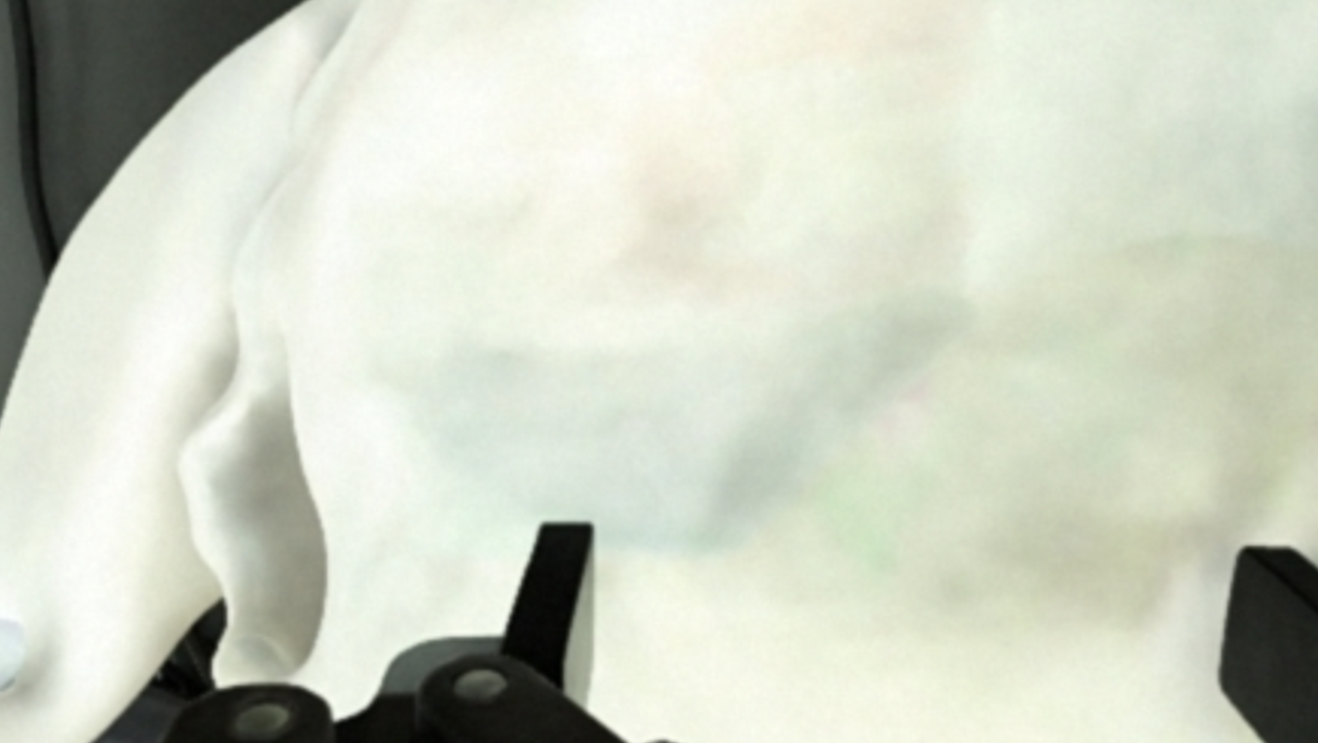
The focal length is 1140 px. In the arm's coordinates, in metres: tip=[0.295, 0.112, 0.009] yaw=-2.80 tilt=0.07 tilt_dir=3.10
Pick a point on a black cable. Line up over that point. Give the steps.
Black cable: at (25, 62)
Going straight down, the gripper lands at: (888, 546)
Error right in the picture ~ -0.272 m
Error up in the picture ~ 0.045 m
Picture right, in the arm's axes = (cos(yaw), sin(yaw)) = (cos(-2.80), sin(-2.80)) = (-0.942, -0.335)
Picture up, in the arm's axes = (-sin(yaw), cos(yaw)) = (0.335, -0.942)
Move = error right * picture right + error up * picture up = -0.272 * (-0.942, -0.335) + 0.045 * (0.335, -0.942) = (0.271, 0.049) m
Target = tip + move = (0.295, 0.112) + (0.271, 0.049) = (0.566, 0.161) m
Length of the move = sqrt(0.271**2 + 0.049**2) = 0.275 m
Already lined up (within 0.02 m)? 0.275 >= 0.02, so no
